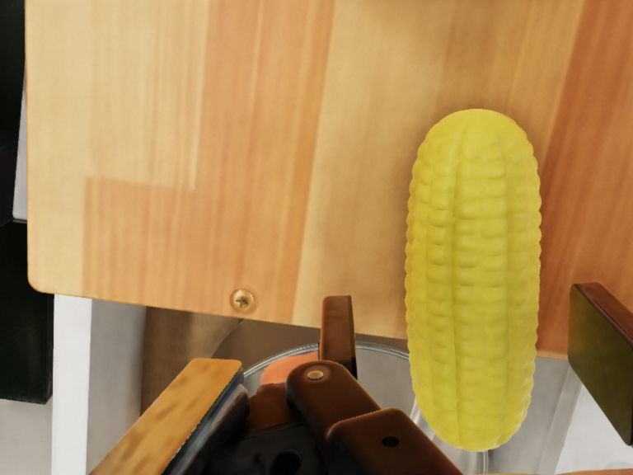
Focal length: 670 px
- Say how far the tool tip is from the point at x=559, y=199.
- approx. 4.3 cm
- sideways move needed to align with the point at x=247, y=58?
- 5.4 cm left
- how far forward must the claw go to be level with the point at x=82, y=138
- approx. 2.0 cm
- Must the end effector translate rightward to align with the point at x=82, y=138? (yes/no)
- no
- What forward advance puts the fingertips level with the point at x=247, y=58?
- approx. 1.9 cm
